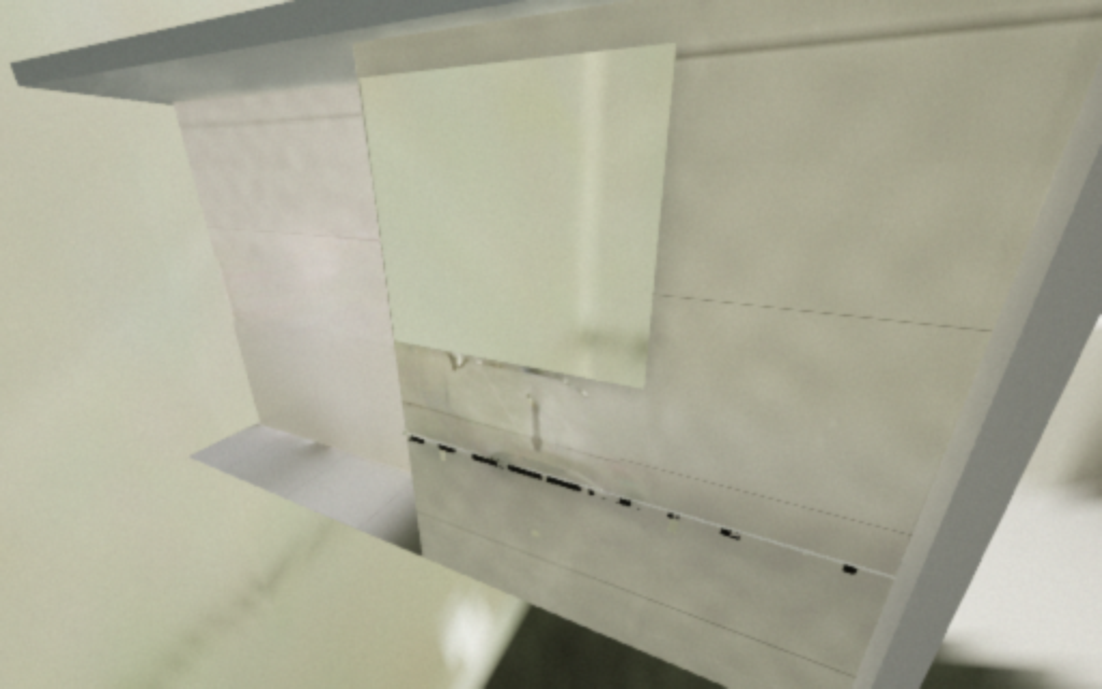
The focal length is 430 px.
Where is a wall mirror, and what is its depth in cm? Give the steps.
Position in the image: (463, 179)
Edge pixels: (490, 359), (518, 60)
Apparent span = sqrt((518 - 490)^2 + (359 - 60)^2) = 300 px
True span: about 95.4 cm
Depth = focal length * true span / apparent span = 430 * 95.4 / 300 = 136.7 cm
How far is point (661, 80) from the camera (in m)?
1.103
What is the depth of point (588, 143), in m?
1.227
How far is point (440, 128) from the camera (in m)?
1.402
